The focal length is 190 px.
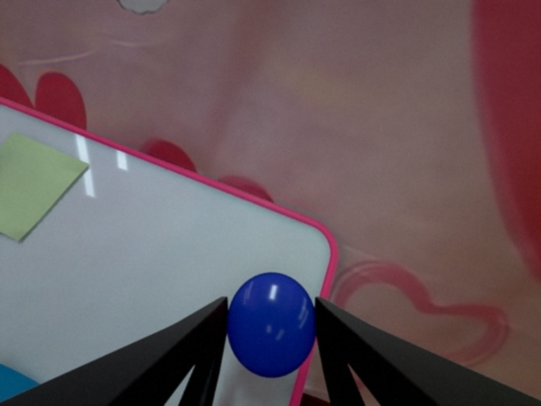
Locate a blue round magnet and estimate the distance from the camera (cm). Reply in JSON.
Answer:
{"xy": [270, 326], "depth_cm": 7.7}

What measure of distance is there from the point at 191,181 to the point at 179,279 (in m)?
0.08

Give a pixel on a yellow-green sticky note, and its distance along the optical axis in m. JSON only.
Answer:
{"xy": [34, 178], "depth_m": 0.166}

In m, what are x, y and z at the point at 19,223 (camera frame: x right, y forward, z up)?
(-0.199, 0.151, -0.016)

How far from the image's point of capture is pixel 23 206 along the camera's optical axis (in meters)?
0.16

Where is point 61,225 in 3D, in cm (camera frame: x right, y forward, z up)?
(-16.8, 15.2, -1.8)

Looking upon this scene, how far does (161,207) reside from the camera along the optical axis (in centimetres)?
15.8

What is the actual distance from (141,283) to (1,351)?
0.09 m

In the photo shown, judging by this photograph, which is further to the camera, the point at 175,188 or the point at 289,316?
the point at 175,188

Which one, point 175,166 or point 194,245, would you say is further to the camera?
point 175,166

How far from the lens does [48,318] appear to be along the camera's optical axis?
0.13 metres

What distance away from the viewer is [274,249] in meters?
0.15

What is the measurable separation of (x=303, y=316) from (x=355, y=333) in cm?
3.8

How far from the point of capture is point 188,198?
0.16 m

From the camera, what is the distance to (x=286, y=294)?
0.273ft

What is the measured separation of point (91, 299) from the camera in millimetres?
132

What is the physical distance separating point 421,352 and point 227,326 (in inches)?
2.76

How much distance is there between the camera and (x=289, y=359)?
75mm

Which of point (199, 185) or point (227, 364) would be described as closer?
point (227, 364)
